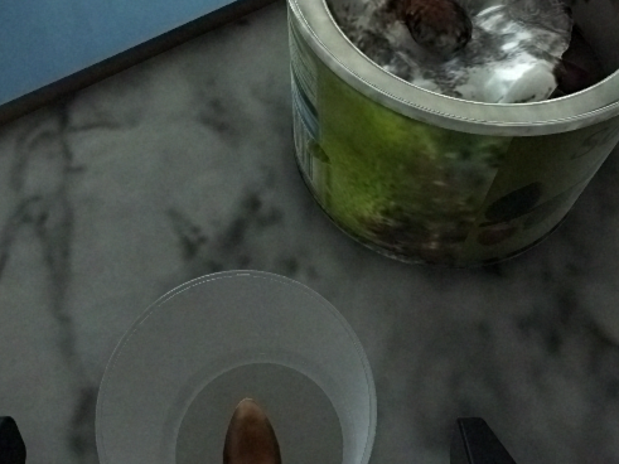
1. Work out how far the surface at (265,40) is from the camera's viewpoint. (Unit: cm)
20.6 centimetres
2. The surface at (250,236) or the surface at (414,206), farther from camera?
the surface at (250,236)
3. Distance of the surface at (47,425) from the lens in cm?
15.4 centimetres
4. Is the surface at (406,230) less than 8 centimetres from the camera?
no
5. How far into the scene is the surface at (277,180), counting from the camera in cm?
18.3 centimetres
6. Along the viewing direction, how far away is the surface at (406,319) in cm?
16.5 centimetres
